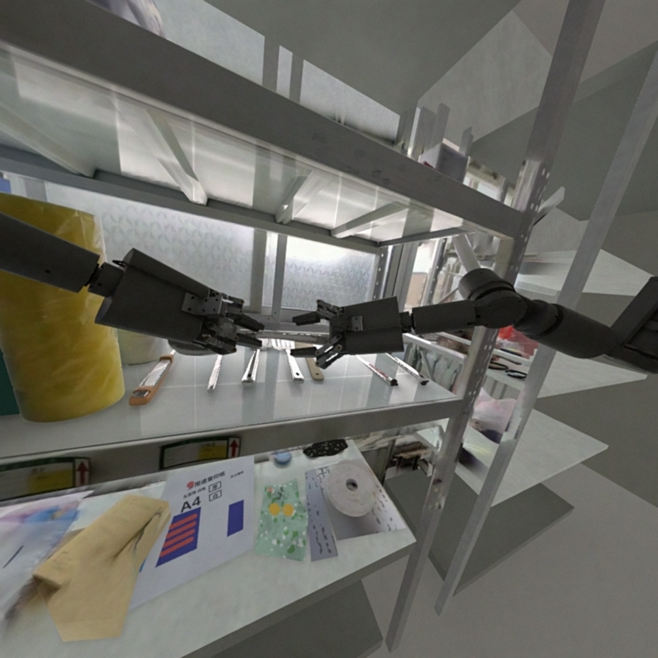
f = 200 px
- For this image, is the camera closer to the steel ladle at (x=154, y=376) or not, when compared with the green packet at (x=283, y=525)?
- Yes
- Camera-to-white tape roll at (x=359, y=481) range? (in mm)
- Around 729 mm
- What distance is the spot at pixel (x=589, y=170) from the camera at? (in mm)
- Around 875 mm
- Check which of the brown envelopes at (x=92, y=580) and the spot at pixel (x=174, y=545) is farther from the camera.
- The spot at pixel (x=174, y=545)
